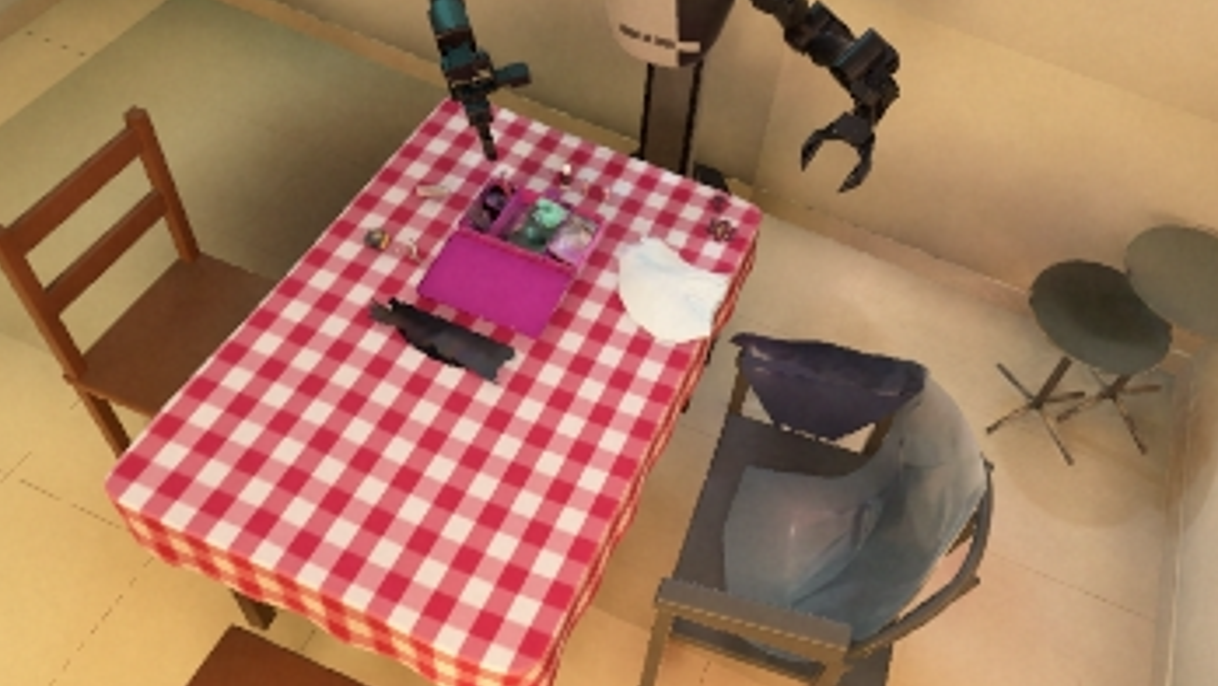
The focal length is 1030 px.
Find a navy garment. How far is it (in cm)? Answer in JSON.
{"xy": [813, 400], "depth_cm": 231.4}
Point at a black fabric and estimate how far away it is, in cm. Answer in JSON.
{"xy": [474, 351], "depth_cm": 206.4}
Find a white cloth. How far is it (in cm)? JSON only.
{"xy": [673, 285], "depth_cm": 223.1}
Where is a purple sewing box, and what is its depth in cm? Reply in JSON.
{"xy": [523, 281], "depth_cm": 219.1}
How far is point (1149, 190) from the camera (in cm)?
289.0
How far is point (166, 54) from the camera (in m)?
3.61
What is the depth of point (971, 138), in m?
3.00
